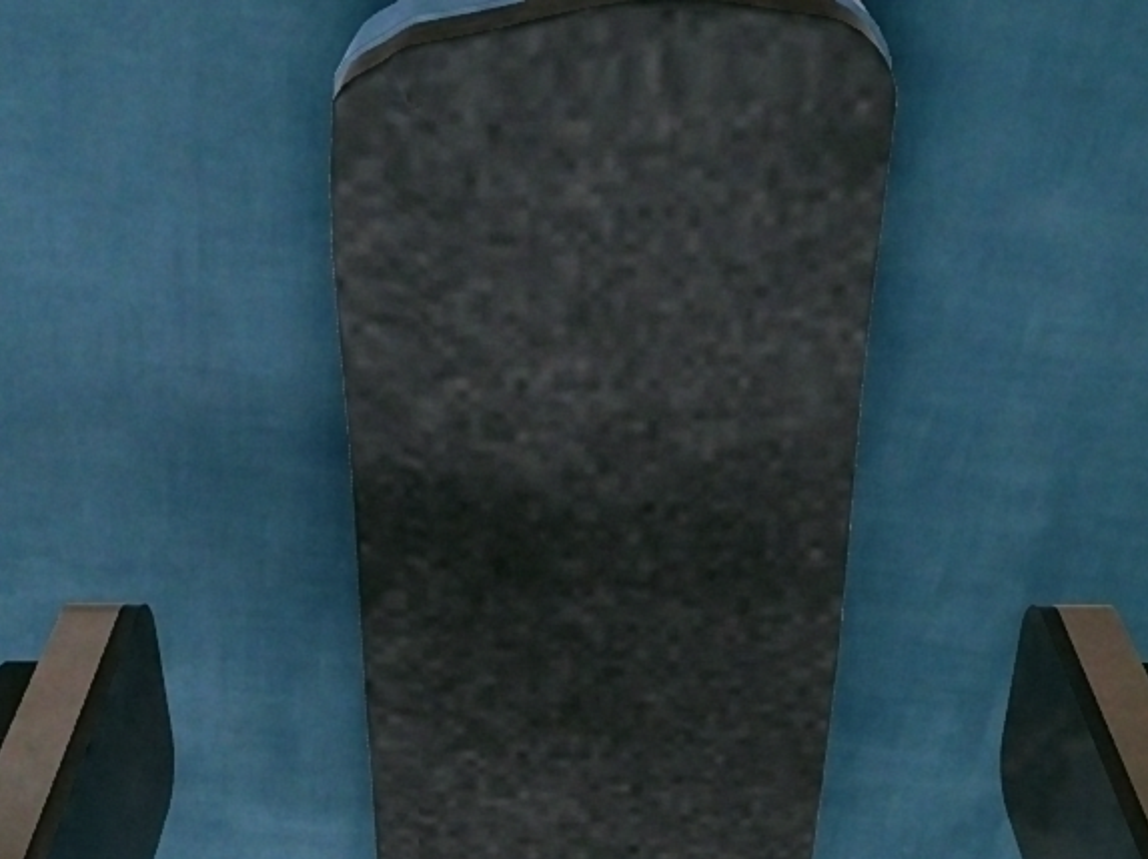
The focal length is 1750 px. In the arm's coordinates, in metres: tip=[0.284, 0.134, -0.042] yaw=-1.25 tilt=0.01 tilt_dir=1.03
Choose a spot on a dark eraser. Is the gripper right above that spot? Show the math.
Dark eraser: at (638, 395)
Where the gripper would land: (586, 510)
Offset right in the image ~ 0.005 m
Offset up in the image ~ 0.013 m
Image right, in the arm's axes = (cos(yaw), sin(yaw)) = (cos(-1.25), sin(-1.25)) = (0.315, -0.949)
Image up, in the arm's axes = (-sin(yaw), cos(yaw)) = (0.949, 0.315)
Move = offset right * image right + offset up * image up = 0.005 * (0.315, -0.949) + 0.013 * (0.949, 0.315) = (0.014, -0.001) m
New position = tip + move = (0.284, 0.134) + (0.014, -0.001) = (0.298, 0.133) m
Length of the move = sqrt(0.014**2 + (-0.001)**2) = 0.014 m
Lined up (within 0.02 m)? 0.014 < 0.02, so yes
